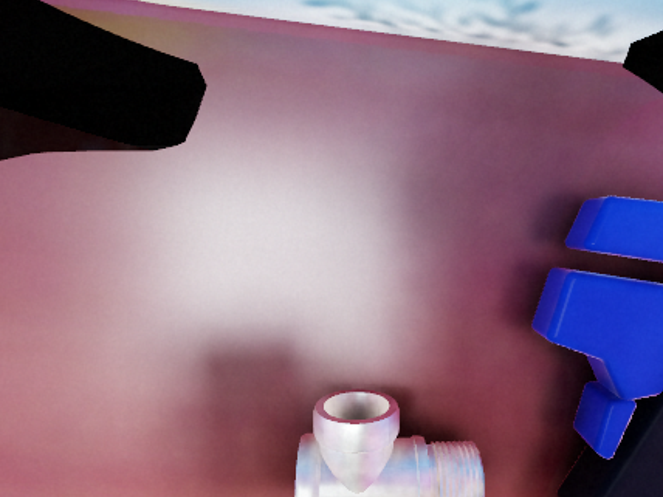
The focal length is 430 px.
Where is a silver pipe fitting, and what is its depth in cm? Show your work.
Location: (341, 460)
Edge pixels: (297, 462), (476, 446)
Size in pixels = sqrt((476 - 297)^2 + (462 - 446)^2) = 180 px
True size: about 5.3 cm
Depth = focal length * true size / size in pixels = 430 * 5.3 / 180 = 12.7 cm
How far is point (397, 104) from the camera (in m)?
0.130
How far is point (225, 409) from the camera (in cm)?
14.0
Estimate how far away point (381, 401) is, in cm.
13.3
